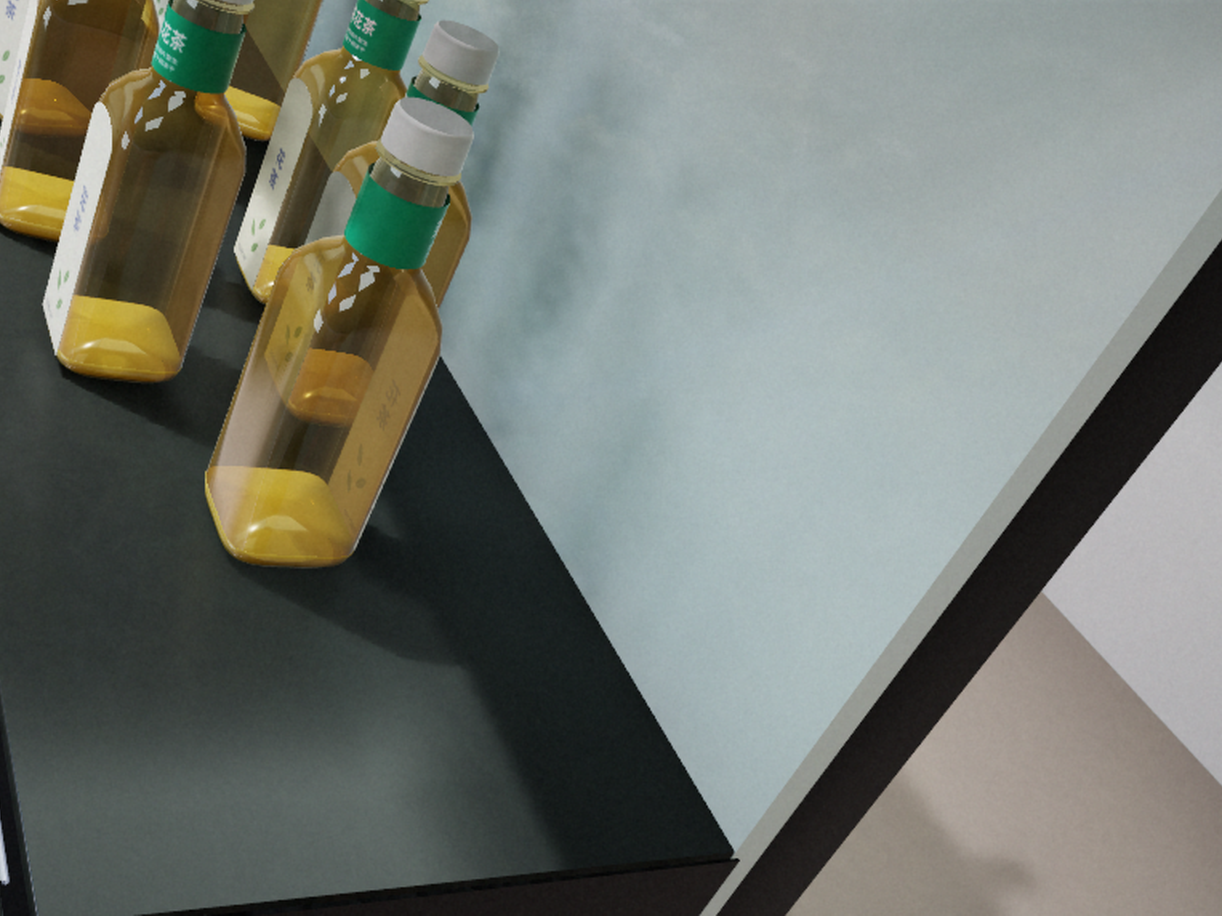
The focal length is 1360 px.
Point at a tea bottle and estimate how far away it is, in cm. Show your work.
Pixel: (133, 306)
Opposite edges: (78, 166), (233, 206)
Apparent size = sqrt((233 - 78)^2 + (206 - 166)^2) = 160 px
Real size: about 7.2 cm
Depth = focal length * real size / apparent size = 1360 * 7.2 / 160 = 61.2 cm
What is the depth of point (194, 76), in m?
0.554
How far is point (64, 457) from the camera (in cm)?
56.5
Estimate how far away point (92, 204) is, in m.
0.574
